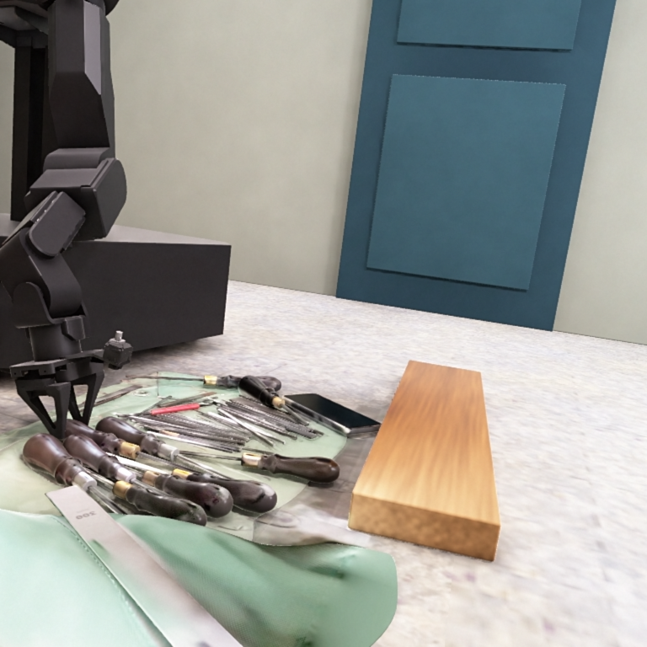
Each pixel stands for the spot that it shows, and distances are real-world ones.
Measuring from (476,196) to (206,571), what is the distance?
2.079 m

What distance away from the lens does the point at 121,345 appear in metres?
0.729

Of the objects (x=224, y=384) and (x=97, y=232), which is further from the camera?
(x=224, y=384)

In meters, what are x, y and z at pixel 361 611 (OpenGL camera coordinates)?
(0.033, -0.251, -0.514)

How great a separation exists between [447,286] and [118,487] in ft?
6.412

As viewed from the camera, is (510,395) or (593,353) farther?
(593,353)

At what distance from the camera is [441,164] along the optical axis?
2.353 metres

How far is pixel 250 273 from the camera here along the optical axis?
2695 mm

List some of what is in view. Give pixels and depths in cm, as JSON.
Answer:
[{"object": "steel ruler", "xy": [132, 563], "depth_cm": 50.9}, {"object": "thin metal chisel", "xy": [213, 419], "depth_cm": 92.0}, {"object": "black phone", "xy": [336, 414], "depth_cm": 99.1}, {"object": "brown wooden plank", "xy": [430, 488], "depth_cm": 67.8}]

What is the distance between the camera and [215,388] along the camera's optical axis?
3.568ft

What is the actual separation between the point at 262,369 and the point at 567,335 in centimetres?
148.8

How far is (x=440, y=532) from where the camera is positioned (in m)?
0.629

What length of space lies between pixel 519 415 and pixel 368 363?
0.401 m

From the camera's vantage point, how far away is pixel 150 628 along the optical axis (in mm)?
458

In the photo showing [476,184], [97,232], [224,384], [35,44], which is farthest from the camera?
[476,184]

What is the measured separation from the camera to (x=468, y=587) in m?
0.573

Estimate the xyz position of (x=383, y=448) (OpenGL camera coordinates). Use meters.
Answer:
(0.080, -0.166, -0.780)

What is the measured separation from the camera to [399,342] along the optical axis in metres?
1.748
